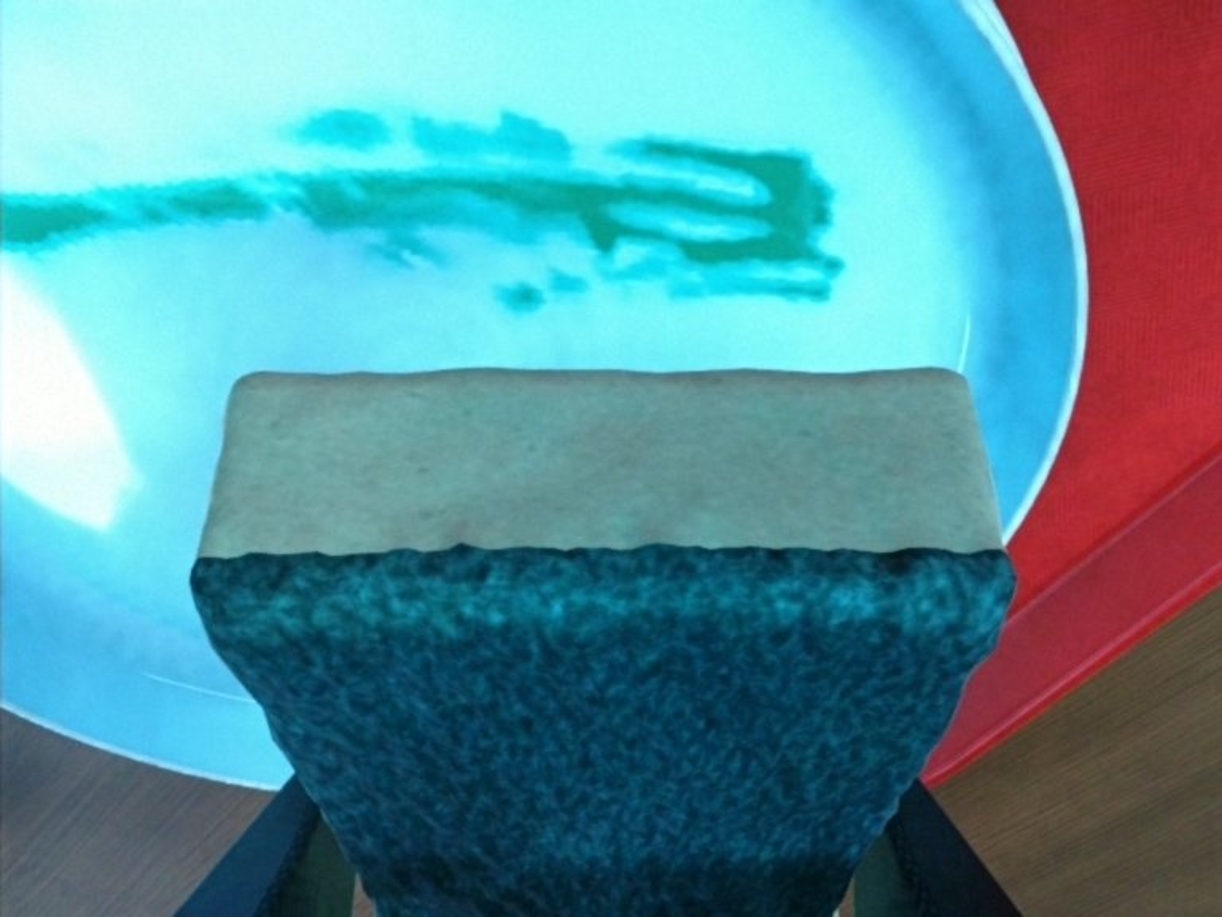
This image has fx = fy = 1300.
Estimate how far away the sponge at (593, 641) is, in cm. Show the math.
Actual span ≈ 5.1 cm
Edge pixels: (208, 641), (997, 641)
Span in pixels = 997 - 208 = 789 px
Depth = focal length × actual span / span in pixels = 1300 × 5.1 / 789 = 8.4 cm
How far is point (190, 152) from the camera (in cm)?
16.4
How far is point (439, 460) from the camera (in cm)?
9.1
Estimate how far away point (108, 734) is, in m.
0.226
